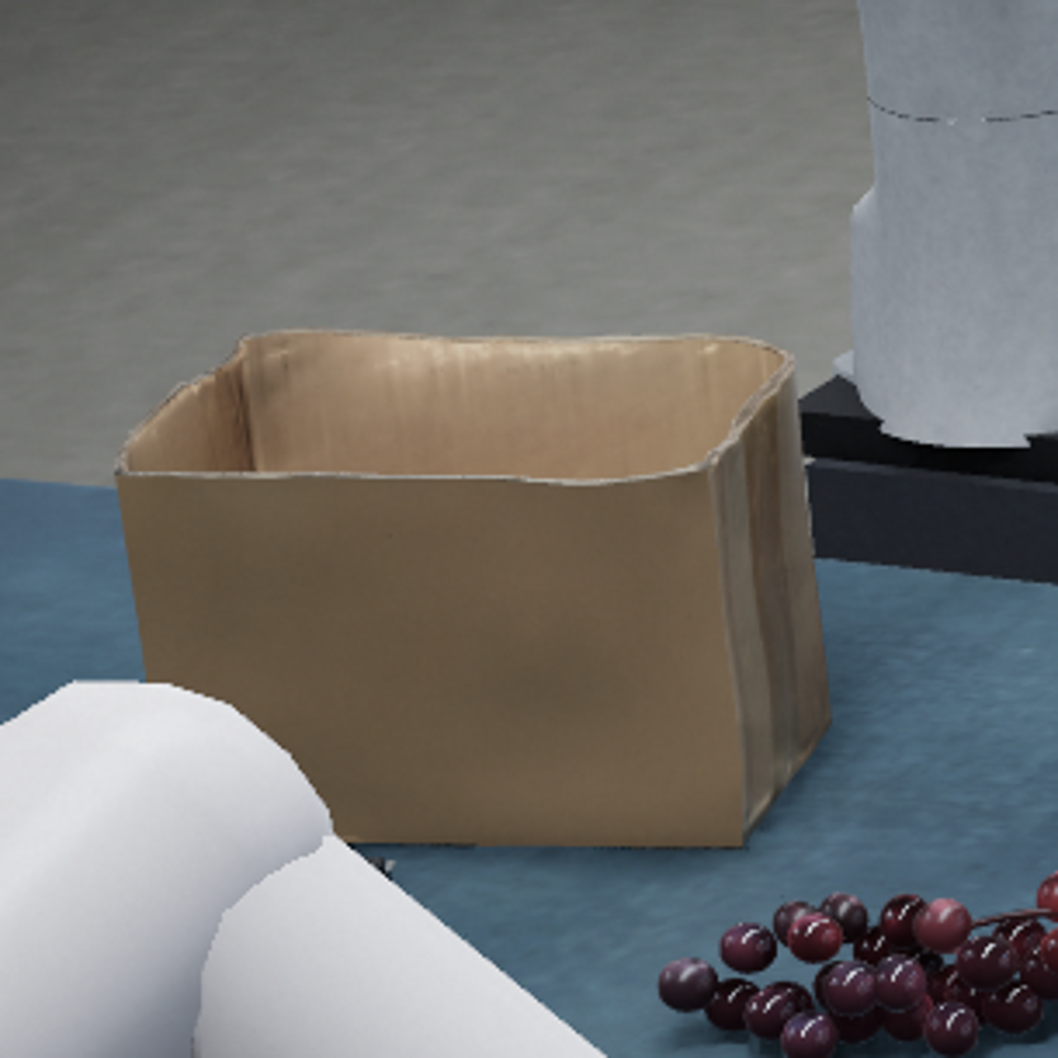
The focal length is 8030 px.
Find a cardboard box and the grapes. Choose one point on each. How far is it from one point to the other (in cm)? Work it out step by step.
Cardboard box: pixel (646, 553), depth: about 299.1 cm
Grapes: pixel (855, 1000), depth: about 282.5 cm
Gap in the image plane: about 18.0 cm
Depth gap = 299.1 - 282.5 = 16.6 cm
Distance = sqrt(gap in the image plane^2 + depth gap^2) = sqrt(18.0^2 + 16.6^2) = 24.5 cm
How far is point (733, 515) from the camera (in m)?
3.00
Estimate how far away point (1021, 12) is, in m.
3.36
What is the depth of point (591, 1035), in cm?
288.1
